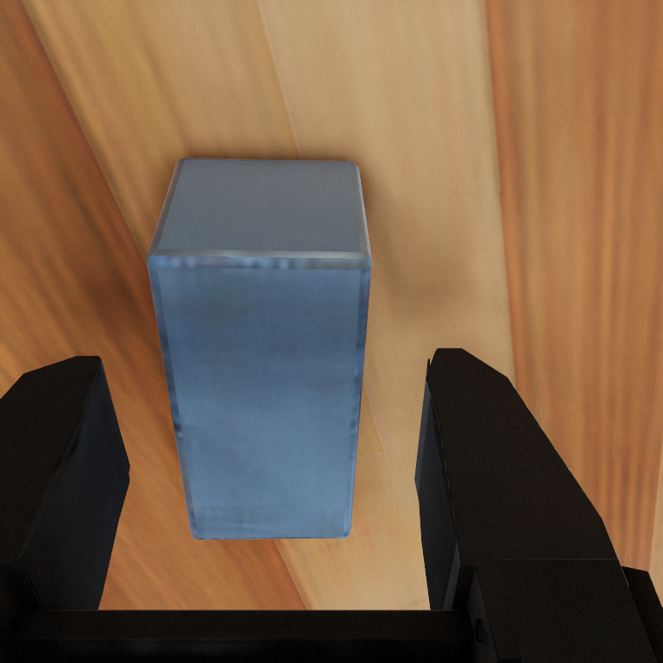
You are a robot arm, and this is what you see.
- depth of pixel (173, 195): 10.0 centimetres
- depth of the blue bar @ (279, 279): 9.1 centimetres
- depth of pixel (113, 306): 12.9 centimetres
- depth of pixel (515, 416): 9.3 centimetres
- depth of pixel (382, 407): 14.7 centimetres
- depth of pixel (305, 488): 11.7 centimetres
